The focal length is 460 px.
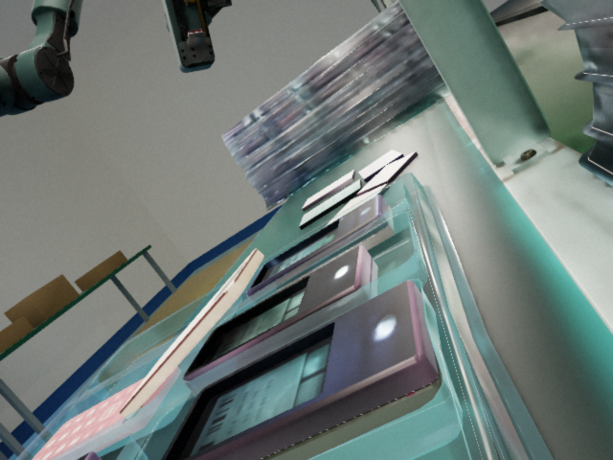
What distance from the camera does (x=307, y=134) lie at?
781 millimetres

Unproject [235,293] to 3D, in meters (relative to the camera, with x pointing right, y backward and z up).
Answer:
(-0.034, -0.216, -0.030)

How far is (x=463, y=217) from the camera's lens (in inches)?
9.72

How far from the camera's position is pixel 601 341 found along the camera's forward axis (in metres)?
0.118

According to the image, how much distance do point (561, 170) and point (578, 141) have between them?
8.3 cm

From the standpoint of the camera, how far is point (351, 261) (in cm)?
23.1

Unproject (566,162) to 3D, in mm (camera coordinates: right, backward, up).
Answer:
(126, -223, 33)

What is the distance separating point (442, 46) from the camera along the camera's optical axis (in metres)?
0.259

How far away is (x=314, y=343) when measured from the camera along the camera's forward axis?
0.600 feet

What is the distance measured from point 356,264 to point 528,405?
11.5 centimetres

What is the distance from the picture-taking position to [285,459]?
0.142 metres

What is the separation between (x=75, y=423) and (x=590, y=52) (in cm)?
35.3

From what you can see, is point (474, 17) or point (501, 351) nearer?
point (501, 351)

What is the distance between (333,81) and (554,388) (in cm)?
69.7

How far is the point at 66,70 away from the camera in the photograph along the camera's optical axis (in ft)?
2.293

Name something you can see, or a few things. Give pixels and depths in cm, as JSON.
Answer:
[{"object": "grey metal post", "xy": [497, 80], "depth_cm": 26.0}, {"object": "thin rectangular block", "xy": [346, 196], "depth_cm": 46.9}]

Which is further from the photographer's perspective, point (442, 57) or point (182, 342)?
point (442, 57)

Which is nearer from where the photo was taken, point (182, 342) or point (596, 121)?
point (596, 121)
